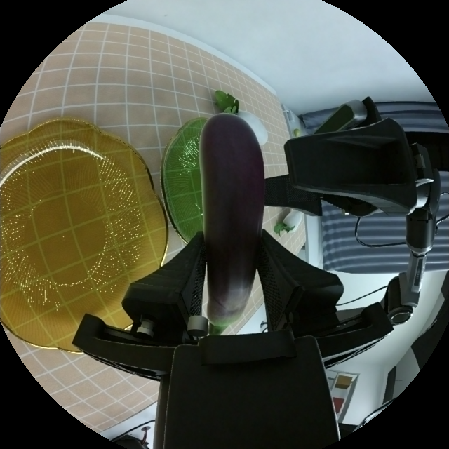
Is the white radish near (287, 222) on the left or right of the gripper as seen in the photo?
right
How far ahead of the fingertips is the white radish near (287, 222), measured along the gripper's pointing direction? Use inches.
13.5
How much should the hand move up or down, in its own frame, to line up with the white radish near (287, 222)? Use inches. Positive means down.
7.0
